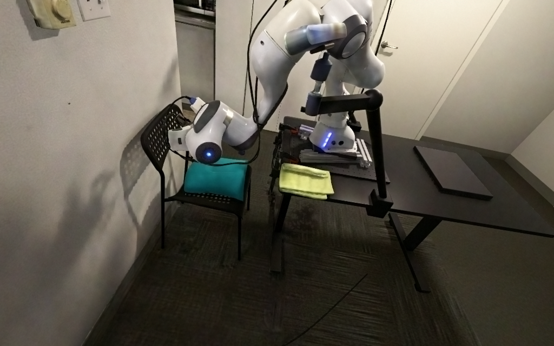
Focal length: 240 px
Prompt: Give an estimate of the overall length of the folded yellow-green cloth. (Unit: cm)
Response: About 21.3 cm

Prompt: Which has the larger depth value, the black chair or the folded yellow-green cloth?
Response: The black chair

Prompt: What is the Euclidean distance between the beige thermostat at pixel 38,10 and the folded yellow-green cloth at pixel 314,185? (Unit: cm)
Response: About 88.8 cm

